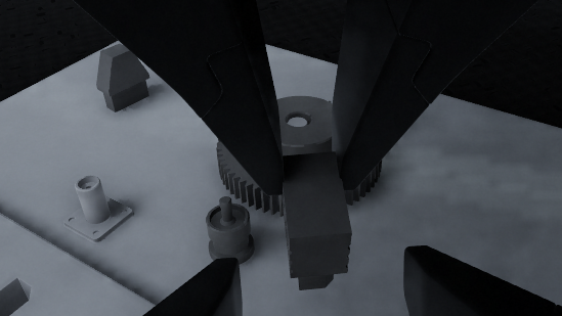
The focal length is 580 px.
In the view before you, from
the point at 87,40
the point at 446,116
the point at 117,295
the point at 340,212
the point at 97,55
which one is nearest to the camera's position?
the point at 340,212

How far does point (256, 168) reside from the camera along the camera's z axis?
113 millimetres

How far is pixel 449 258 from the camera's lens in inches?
3.84

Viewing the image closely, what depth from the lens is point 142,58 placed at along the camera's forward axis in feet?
0.264

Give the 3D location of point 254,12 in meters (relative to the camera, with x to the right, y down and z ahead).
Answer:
(-0.005, -0.026, 0.105)

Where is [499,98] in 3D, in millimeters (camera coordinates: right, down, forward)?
(102, -28, 270)

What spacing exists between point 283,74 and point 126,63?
7.4 cm

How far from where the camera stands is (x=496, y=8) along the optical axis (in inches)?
2.97

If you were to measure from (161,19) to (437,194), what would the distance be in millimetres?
155

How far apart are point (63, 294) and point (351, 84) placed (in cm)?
11.1

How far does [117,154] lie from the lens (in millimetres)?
235

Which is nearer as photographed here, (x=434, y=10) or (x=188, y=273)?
(x=434, y=10)

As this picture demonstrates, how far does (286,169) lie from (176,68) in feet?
0.148

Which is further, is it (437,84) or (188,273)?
(188,273)

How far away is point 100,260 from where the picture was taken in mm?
189

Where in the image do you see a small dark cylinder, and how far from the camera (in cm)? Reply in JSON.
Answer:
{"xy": [224, 229], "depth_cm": 17.7}

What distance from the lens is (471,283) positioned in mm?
84

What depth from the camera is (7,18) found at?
1.181 ft

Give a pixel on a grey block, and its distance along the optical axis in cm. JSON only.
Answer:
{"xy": [303, 194], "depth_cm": 11.8}
